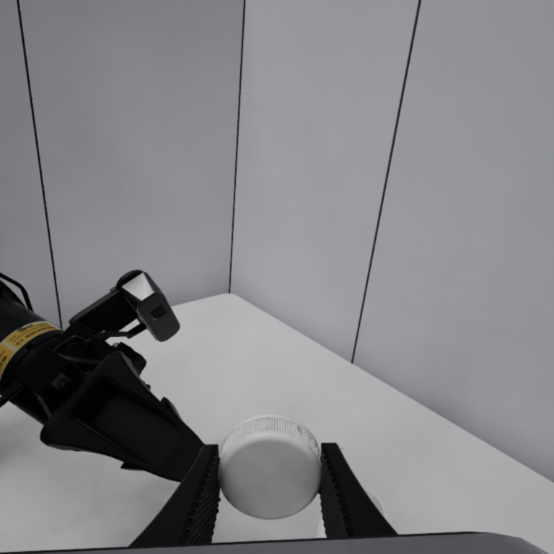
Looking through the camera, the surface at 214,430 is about twenty inches away.
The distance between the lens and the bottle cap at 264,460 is five inches.
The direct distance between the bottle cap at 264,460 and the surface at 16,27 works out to twenty-eight inches.
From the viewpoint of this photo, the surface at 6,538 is fourteen inches away.
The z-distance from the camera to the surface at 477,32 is eighteen inches.
